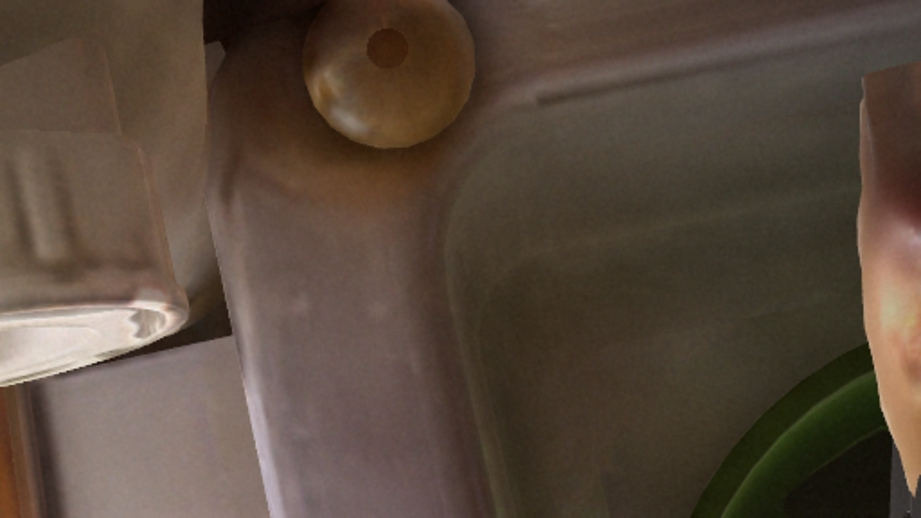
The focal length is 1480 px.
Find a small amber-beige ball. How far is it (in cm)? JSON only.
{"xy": [349, 53], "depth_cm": 28.4}
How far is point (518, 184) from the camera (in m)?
0.34
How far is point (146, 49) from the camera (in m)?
0.21
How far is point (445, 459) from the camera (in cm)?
28.6
